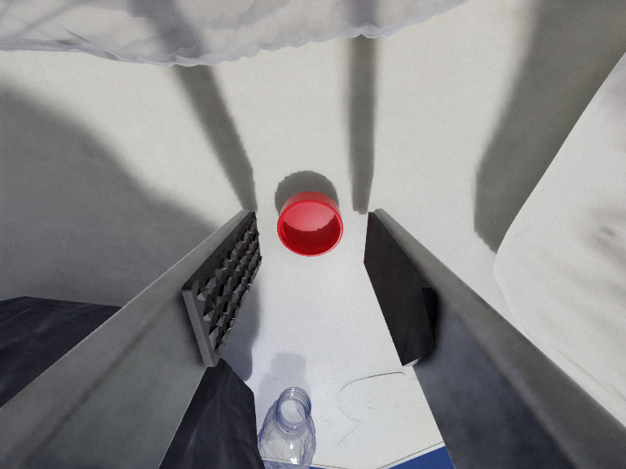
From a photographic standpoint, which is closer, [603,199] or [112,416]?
[112,416]

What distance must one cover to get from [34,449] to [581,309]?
0.112 meters

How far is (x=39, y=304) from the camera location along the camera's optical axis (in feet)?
0.428

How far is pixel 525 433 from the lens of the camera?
2.4 centimetres

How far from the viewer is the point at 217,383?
139 mm

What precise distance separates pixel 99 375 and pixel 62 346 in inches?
4.87

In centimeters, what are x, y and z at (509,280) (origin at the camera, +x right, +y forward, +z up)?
(7.8, 8.6, -1.8)

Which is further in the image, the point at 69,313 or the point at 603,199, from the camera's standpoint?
the point at 69,313

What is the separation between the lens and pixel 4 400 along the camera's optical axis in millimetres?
76

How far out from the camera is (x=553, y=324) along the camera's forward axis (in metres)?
0.067

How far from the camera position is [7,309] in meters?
0.121

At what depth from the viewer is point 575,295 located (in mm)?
63

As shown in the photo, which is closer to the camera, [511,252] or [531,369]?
[531,369]

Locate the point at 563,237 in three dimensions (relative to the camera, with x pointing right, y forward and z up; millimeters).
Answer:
(79, 68, -1)

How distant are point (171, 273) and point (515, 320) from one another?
12.3 cm

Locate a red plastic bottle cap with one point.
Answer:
(308, 234)

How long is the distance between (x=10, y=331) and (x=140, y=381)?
0.143 meters

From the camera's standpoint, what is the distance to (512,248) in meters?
0.086
